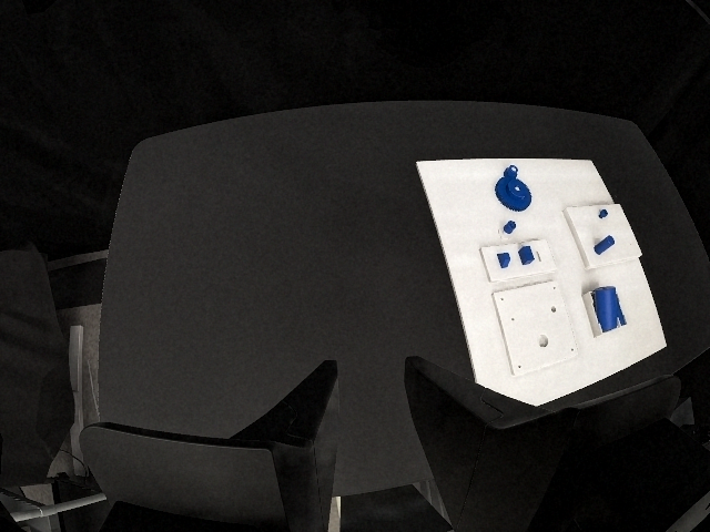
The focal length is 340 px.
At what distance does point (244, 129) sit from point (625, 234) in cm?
68.9

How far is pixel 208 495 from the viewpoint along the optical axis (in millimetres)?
32

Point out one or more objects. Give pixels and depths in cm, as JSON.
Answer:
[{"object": "large blue gear", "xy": [511, 201], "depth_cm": 46.3}, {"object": "thick blue cylinder", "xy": [604, 317], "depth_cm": 37.4}]

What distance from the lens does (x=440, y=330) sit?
40.0cm

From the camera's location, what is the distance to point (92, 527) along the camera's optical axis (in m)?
0.73

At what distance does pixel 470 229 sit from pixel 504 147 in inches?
8.06

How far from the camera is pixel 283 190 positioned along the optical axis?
47.2 centimetres

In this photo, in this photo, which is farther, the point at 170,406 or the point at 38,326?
the point at 38,326

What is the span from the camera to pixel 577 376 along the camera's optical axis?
37.1 cm

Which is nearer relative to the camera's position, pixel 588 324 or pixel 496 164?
pixel 588 324

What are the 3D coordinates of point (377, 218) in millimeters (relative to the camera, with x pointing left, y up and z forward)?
(-31, 65, 458)

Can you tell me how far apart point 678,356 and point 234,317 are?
0.73 m

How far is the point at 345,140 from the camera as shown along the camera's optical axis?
51.5cm

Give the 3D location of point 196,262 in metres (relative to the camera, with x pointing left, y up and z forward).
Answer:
(0.216, 0.005, 0.423)

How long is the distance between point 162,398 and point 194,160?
372 mm

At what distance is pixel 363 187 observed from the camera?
0.48 metres

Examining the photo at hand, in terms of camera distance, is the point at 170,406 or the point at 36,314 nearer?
the point at 170,406

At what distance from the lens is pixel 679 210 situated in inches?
20.36
